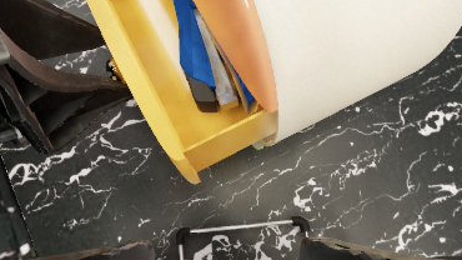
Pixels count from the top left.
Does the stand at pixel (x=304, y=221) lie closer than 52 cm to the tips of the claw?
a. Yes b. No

a.

